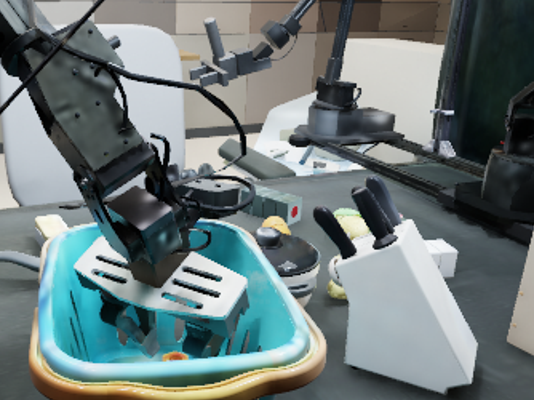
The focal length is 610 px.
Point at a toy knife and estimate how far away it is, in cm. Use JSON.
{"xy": [330, 224], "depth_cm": 55.2}
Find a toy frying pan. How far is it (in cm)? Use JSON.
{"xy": [3, 258], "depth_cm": 71.9}
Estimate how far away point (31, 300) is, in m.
0.70
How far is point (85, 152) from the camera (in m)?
0.40
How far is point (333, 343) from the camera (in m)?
0.62
